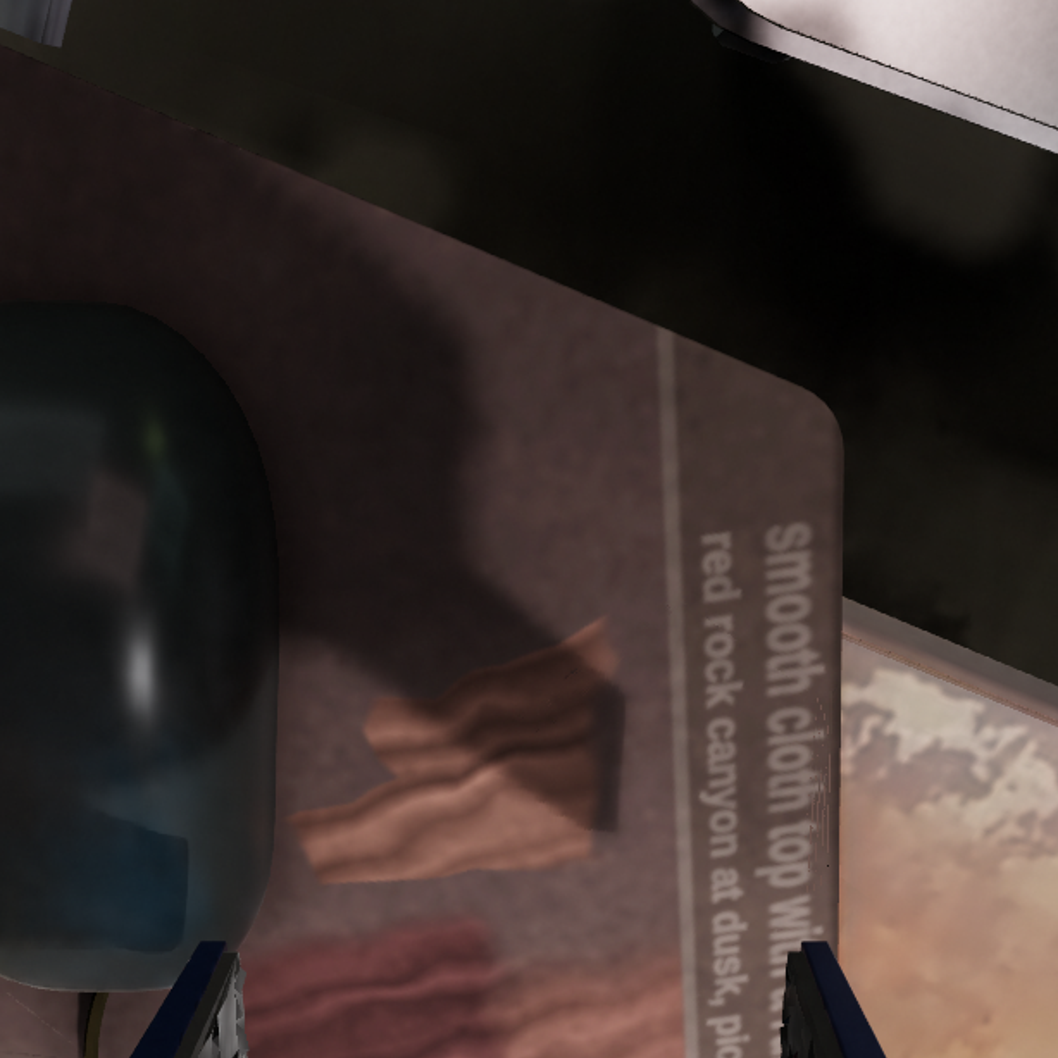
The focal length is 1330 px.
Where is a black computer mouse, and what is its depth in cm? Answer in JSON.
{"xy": [135, 538], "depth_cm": 17.8}
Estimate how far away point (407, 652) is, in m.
0.217
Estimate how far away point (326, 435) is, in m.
0.204
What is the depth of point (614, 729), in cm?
22.4
